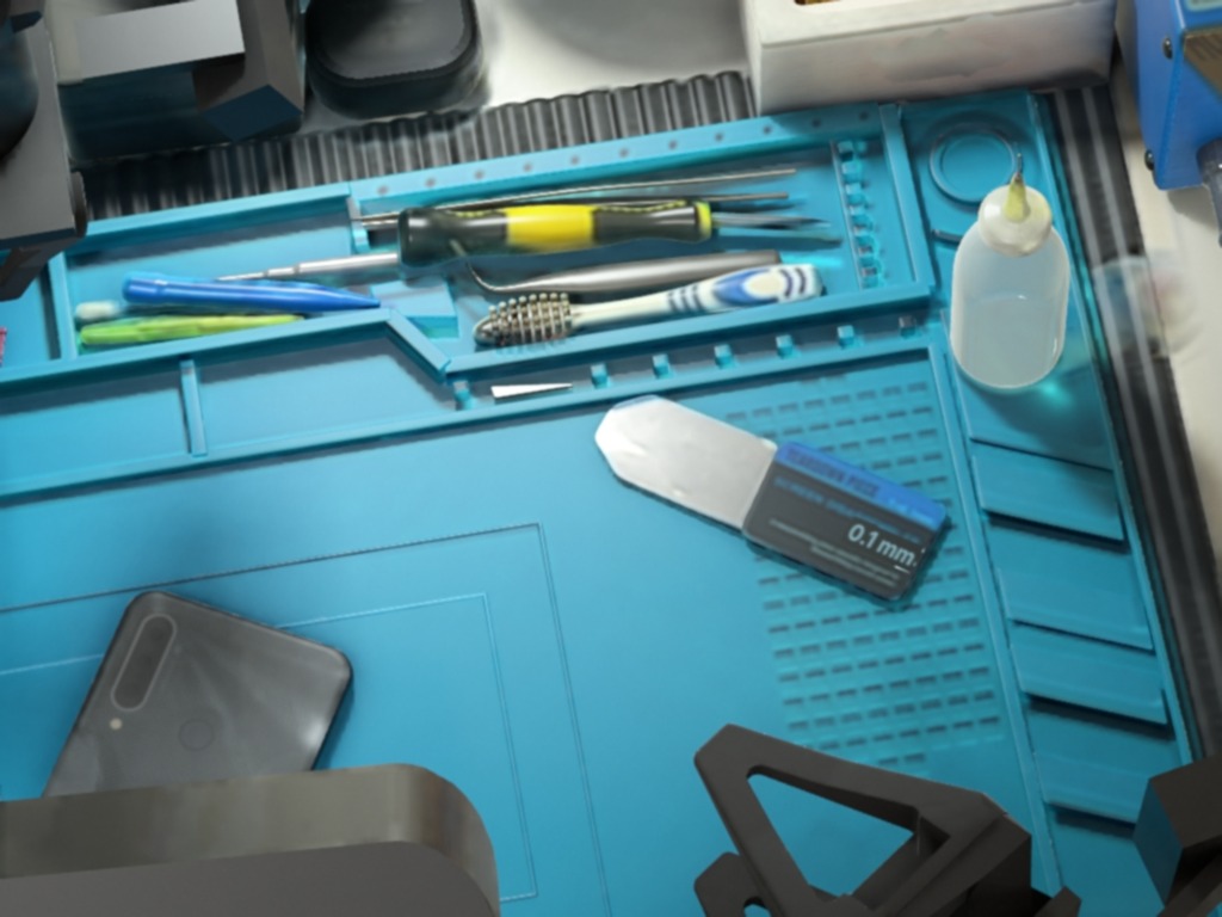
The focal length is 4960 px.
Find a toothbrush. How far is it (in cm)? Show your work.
Location: (689, 303)
Endpoints: (472, 328), (821, 273)
Span in pixels = √((821 − 472)² + (328 − 273)²) = 353 px
Actual span ≈ 11.2 cm
Distance from the camera = focal length × actual span / span in pixels = 4960 × 11.2 / 353 = 157.4 cm
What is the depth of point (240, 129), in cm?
147.3
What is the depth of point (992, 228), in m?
1.497
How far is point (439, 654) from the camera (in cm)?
153.5
